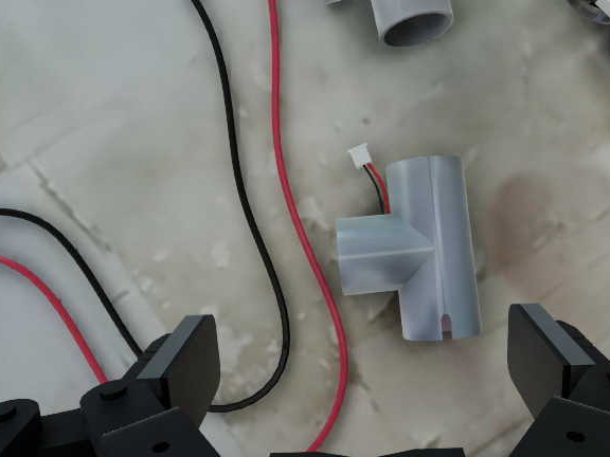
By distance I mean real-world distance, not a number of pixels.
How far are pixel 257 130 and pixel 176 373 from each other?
0.153m

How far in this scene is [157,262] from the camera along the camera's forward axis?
9.84 inches

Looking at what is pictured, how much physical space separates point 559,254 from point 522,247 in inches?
0.66

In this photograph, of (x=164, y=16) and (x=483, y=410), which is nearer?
(x=483, y=410)

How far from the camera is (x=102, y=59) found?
0.260 metres

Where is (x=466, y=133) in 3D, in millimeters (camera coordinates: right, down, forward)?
(74, -44, 236)

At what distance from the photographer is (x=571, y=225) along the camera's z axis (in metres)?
0.227

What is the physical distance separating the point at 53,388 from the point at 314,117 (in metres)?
0.175

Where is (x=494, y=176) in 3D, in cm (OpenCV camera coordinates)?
(8.6, -2.4, 23.3)

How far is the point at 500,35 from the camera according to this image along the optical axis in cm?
23.7

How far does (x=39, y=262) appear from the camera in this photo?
257 mm

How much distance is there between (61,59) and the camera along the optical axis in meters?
0.262

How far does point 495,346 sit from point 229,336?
4.75 inches

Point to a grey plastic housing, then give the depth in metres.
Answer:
[438, 270], 0.201 metres

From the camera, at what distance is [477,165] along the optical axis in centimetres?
23.4

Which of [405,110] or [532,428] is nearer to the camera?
[532,428]

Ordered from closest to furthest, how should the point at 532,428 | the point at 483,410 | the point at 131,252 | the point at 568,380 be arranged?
the point at 532,428 → the point at 568,380 → the point at 483,410 → the point at 131,252

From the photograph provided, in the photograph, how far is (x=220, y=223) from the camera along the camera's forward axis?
247 millimetres
